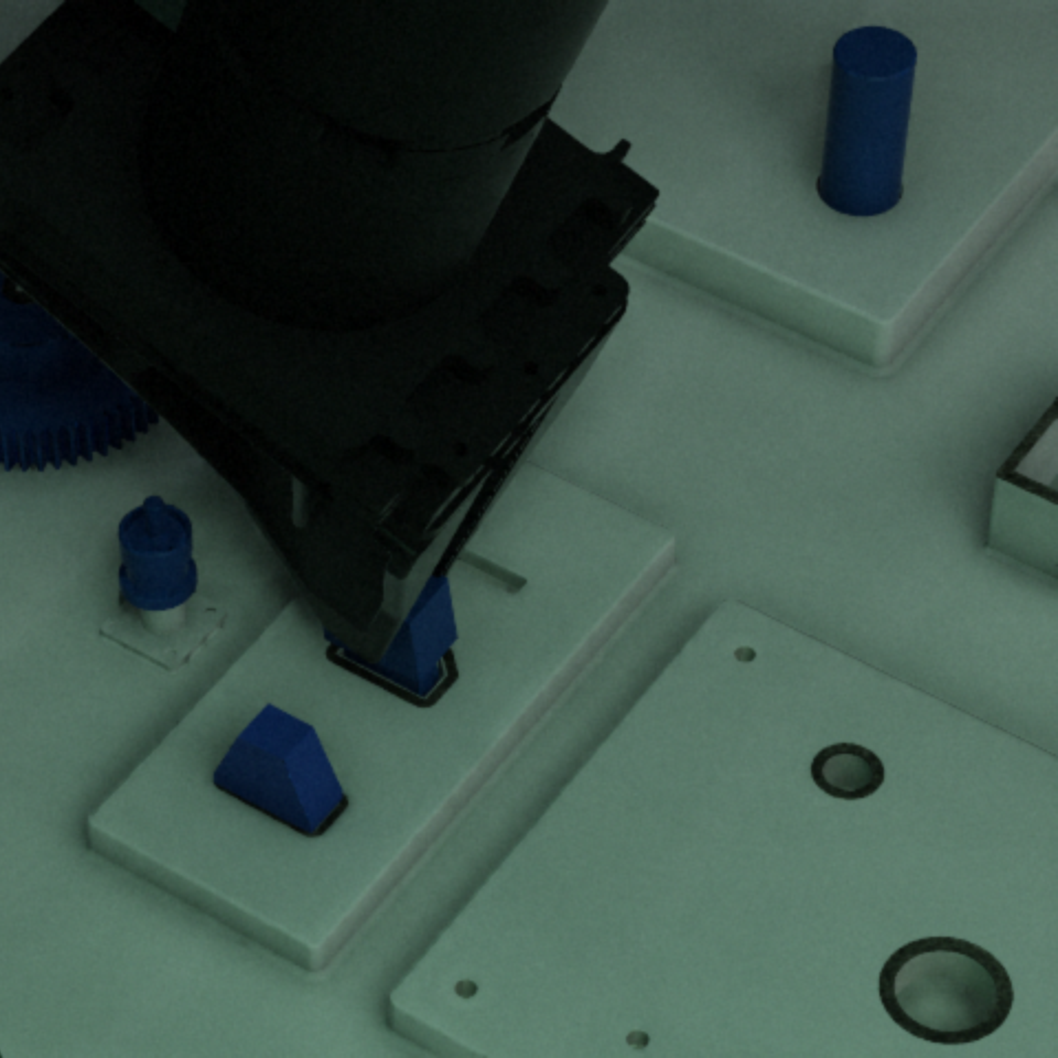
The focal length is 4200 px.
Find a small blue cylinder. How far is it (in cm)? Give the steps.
Location: (858, 153)
Endpoints: (855, 215), (878, 26)
Size in pixels = sqrt((878 - 855)**2 + (215 - 26)**2) = 190 px
Real size ~ 3.9 cm
Depth = focal length * real size / size in pixels = 4200 * 3.9 / 190 = 86.2 cm
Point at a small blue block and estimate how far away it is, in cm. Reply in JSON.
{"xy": [298, 772], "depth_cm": 72.6}
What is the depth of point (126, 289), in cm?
65.4
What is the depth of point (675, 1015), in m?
0.703
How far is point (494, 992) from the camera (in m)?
0.707
